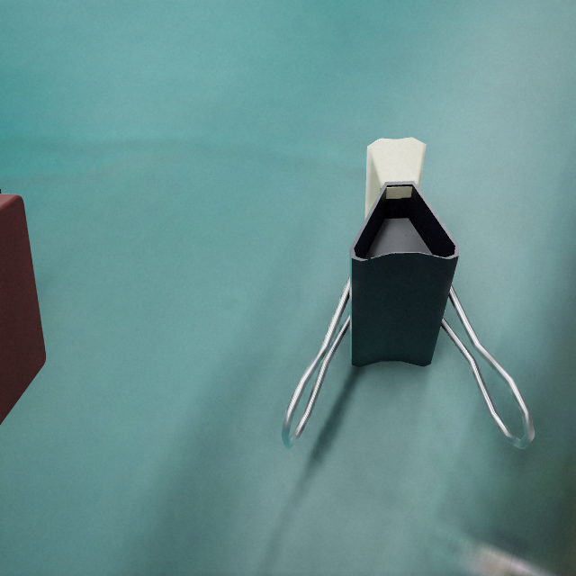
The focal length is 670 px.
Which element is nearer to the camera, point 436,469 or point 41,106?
point 436,469

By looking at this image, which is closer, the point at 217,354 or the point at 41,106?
the point at 217,354

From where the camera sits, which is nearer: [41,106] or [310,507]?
[310,507]

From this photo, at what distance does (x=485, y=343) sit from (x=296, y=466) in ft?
0.152

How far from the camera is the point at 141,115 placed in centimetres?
18.2

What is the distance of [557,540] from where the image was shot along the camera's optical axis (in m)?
0.116

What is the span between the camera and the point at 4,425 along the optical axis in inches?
5.38

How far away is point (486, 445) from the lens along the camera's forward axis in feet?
0.414

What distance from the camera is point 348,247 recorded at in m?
0.153

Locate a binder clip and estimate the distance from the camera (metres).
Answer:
[383,304], 0.115 metres

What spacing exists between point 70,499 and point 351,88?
124 millimetres

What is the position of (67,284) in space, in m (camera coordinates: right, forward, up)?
(-0.051, 0.154, 0.001)

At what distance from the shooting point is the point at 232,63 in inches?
7.51

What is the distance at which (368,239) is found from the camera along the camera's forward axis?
109 millimetres

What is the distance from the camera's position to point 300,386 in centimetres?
10.5

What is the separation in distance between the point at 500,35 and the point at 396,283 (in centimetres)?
11.4

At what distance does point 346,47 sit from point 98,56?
0.073 meters

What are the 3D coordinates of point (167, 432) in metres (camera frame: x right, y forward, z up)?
(-0.024, 0.133, -0.029)
